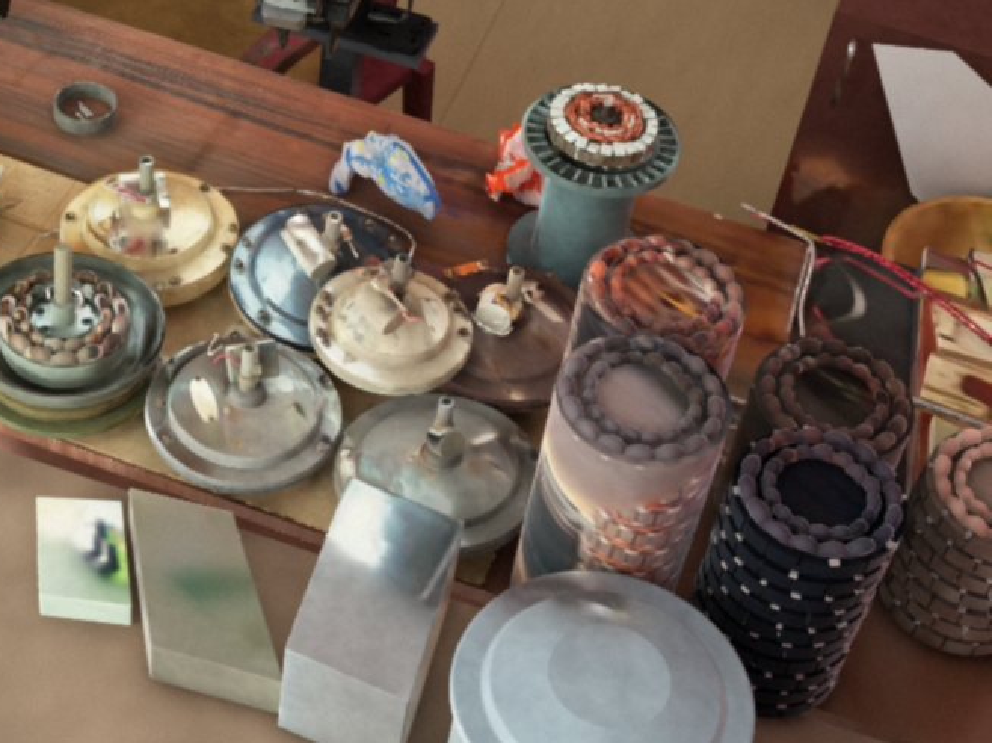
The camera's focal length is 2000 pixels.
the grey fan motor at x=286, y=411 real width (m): 0.19
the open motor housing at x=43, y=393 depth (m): 1.88
